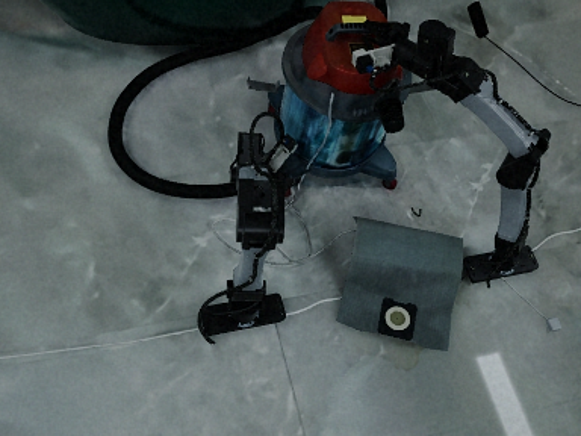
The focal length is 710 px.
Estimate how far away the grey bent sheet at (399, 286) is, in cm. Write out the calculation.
Real span ≈ 27.8 cm
Opposite edges: (390, 335), (411, 227)
Span in pixels = √((411 − 390)² + (335 − 227)²) = 110 px
Depth = focal length × real span ÷ span in pixels = 710 × 27.8 ÷ 110 = 179.4 cm
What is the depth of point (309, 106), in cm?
166.3
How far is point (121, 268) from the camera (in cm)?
173.0
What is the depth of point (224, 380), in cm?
162.6
